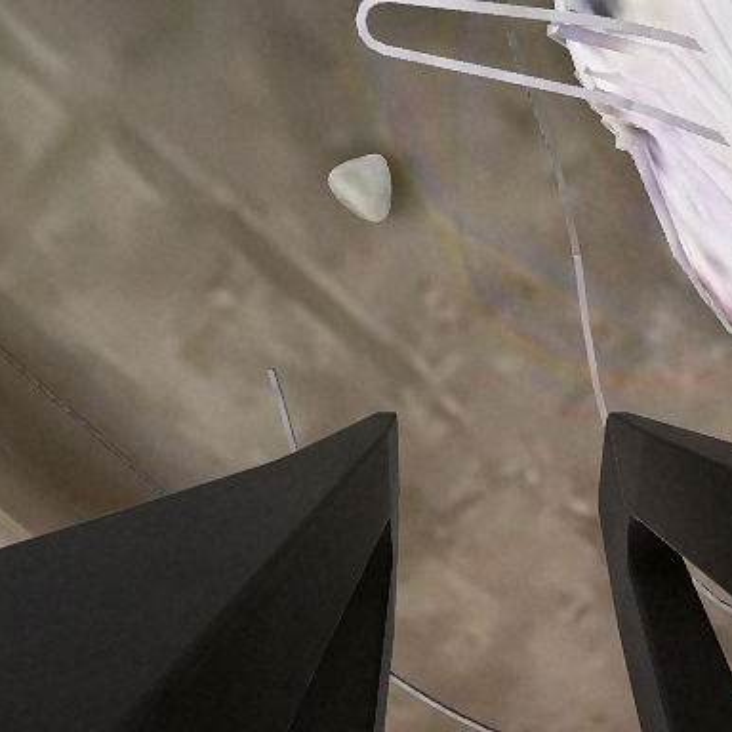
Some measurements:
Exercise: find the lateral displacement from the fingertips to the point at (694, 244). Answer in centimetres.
2.4 centimetres to the right
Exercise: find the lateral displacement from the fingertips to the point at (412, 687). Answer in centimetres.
1.3 centimetres to the left
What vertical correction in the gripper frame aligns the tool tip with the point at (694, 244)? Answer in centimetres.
2.5 centimetres up
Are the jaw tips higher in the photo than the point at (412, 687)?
yes
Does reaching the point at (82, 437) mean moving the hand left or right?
left
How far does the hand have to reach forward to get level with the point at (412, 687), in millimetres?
approx. 29 millimetres
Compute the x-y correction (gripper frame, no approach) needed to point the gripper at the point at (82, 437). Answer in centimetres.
7.0 centimetres to the left and 1.5 centimetres down
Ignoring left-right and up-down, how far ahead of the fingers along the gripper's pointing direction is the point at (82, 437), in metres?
approx. 0.032 metres
